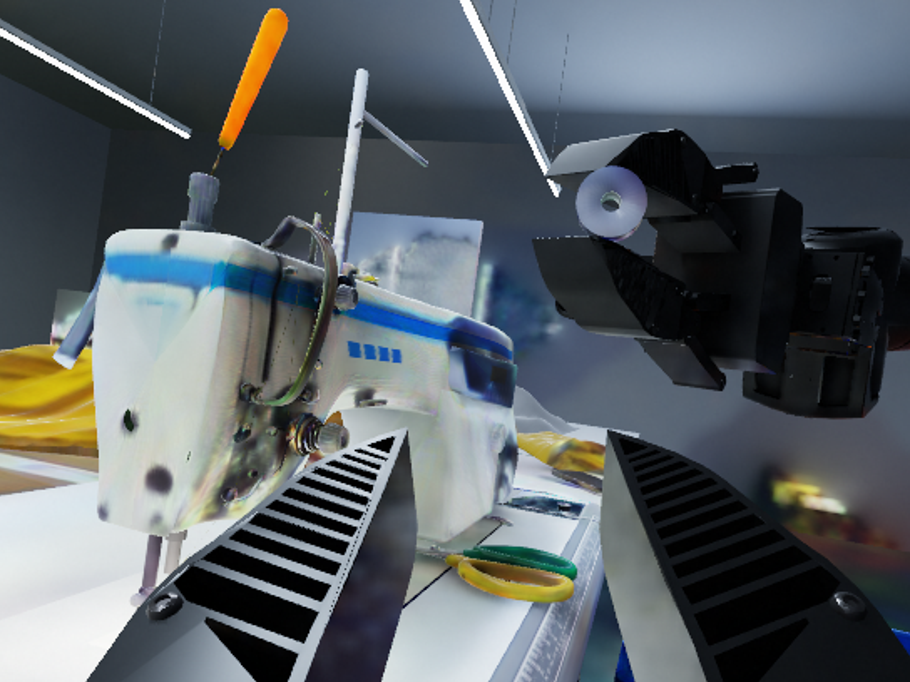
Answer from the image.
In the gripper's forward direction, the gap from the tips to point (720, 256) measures 167 mm.
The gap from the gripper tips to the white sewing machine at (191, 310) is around 243 mm.
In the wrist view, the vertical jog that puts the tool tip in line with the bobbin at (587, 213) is 35 mm up.
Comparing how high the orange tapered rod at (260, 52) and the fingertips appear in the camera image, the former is higher.
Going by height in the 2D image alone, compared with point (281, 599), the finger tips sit higher.
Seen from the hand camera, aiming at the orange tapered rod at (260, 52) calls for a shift up.
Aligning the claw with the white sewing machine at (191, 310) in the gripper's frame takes 156 mm left and 31 mm down.
